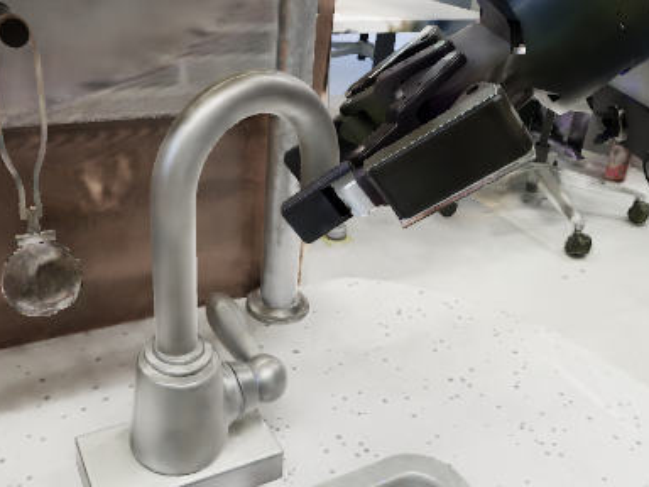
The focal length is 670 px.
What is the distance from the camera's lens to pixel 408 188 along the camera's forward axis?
0.26 metres

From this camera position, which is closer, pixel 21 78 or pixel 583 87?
pixel 583 87

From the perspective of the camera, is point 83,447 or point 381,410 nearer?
point 83,447

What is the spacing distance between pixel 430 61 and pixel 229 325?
168 millimetres

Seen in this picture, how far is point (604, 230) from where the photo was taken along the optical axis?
2.05 metres

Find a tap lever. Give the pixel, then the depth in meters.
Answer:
(254, 372), 0.332 meters

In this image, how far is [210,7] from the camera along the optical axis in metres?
0.35

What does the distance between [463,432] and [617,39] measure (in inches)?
8.77

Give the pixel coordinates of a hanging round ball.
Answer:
[46,264]

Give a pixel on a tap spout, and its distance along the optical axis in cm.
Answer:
[181,183], 26.1 cm

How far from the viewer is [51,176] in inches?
14.89

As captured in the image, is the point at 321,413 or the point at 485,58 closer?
the point at 485,58

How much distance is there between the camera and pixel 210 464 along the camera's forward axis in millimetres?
317

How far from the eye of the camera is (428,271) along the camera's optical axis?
172.2 centimetres

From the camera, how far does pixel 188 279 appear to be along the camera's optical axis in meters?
0.28

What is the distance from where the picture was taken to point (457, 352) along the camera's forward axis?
17.66 inches

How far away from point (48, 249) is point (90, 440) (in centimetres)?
9.7

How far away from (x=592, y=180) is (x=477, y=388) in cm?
186.8

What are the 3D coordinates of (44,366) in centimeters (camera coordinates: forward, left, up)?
(39.8, 16.6, -7.3)

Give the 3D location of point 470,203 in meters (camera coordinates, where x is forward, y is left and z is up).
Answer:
(2.141, -0.464, 0.126)

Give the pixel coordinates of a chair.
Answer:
[546,175]
